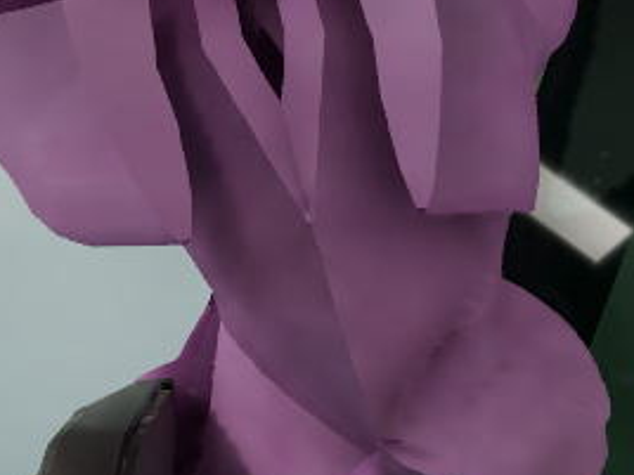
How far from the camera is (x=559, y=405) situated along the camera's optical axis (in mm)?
62

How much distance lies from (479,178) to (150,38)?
0.027 meters

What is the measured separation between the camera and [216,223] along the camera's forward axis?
0.071 m

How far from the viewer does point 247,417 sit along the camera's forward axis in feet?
0.310

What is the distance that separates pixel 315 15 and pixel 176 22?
1.1 cm

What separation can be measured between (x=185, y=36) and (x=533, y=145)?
0.030 meters

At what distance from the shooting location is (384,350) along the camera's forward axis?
2.59 inches

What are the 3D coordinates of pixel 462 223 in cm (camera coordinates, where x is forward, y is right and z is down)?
(7.1, 1.3, -0.1)

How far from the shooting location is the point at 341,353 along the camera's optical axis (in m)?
0.065

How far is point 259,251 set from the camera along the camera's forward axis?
0.225 ft

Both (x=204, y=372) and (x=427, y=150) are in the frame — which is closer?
(x=427, y=150)

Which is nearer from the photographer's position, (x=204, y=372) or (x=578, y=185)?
(x=204, y=372)

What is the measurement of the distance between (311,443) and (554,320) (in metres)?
0.030

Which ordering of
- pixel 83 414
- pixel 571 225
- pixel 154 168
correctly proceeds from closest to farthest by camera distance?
pixel 154 168
pixel 83 414
pixel 571 225

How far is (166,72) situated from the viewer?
0.067 m

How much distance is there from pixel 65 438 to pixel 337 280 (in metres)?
0.031

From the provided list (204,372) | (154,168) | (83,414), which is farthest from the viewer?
(204,372)

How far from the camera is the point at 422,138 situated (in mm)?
61

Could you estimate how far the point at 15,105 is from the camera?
6.4 cm

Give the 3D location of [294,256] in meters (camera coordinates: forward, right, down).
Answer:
(0.066, -0.002, 0.002)

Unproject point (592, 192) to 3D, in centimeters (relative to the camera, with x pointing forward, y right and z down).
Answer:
(14.1, 4.7, -0.8)

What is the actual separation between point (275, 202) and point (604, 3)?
0.327 ft

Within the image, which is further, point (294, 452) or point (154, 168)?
point (294, 452)
